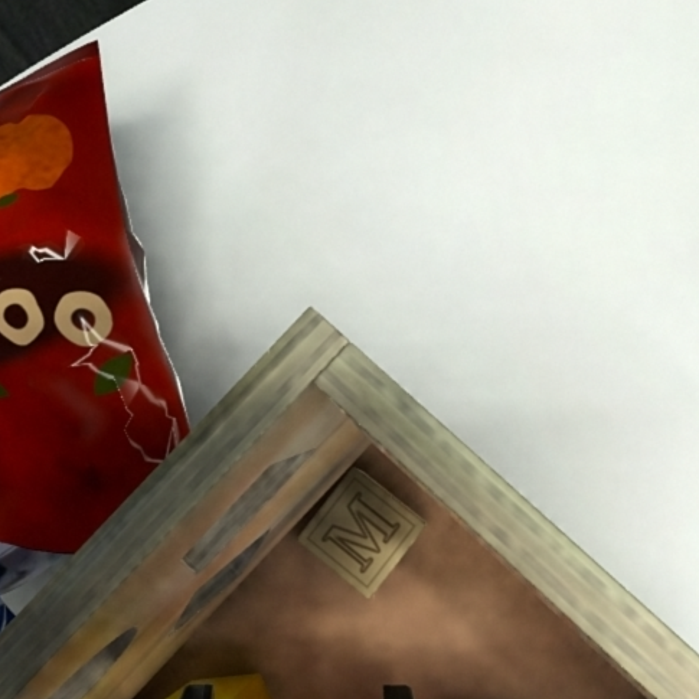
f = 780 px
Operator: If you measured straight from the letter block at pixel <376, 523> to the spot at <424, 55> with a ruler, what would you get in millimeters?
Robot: approximately 176 mm
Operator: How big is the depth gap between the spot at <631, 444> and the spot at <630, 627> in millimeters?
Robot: approximately 143 mm
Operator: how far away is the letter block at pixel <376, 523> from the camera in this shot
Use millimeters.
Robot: approximately 232 mm
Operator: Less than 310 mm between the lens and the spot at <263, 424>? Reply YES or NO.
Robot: YES
